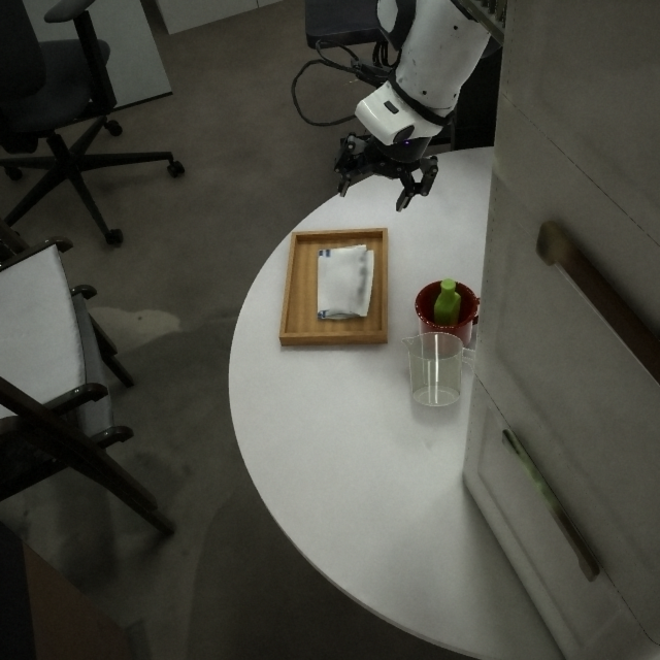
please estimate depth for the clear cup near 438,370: approximately 0.918 m
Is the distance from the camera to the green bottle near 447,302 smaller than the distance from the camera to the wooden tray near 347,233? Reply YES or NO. YES
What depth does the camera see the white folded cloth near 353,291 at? approximately 1.084 m
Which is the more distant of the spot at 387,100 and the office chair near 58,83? the office chair near 58,83
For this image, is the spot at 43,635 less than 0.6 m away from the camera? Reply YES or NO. NO
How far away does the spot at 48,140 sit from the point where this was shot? approximately 2.293 m
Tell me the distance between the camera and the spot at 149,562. approximately 1.644 m
